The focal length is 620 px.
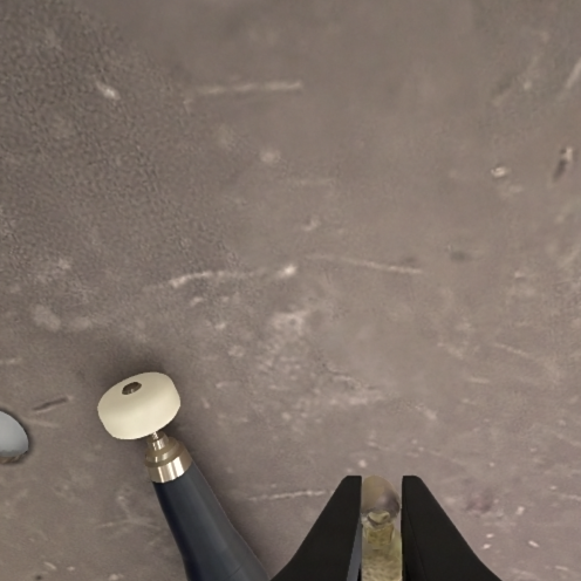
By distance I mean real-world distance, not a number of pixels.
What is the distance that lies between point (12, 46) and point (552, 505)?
18.7 centimetres

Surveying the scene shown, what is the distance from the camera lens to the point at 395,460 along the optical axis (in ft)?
0.59

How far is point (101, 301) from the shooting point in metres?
0.17

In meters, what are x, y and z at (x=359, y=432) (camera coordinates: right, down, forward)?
(0.020, 0.042, 0.178)

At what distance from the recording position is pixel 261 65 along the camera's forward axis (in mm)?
140

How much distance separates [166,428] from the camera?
0.18 meters

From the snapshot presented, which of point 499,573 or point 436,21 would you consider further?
point 499,573

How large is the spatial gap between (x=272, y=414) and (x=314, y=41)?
98 mm

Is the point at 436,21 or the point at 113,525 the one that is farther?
the point at 113,525

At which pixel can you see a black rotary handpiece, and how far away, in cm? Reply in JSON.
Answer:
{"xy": [179, 485], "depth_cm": 17.4}

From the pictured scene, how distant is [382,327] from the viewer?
0.534 ft

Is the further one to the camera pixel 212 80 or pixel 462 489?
pixel 462 489

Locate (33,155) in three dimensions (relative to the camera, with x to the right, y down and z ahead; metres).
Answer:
(-0.059, -0.031, 0.155)

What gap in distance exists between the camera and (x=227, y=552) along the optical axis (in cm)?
18.3

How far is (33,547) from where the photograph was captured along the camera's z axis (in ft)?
0.70

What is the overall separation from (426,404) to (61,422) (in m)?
0.11

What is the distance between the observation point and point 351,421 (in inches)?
6.96
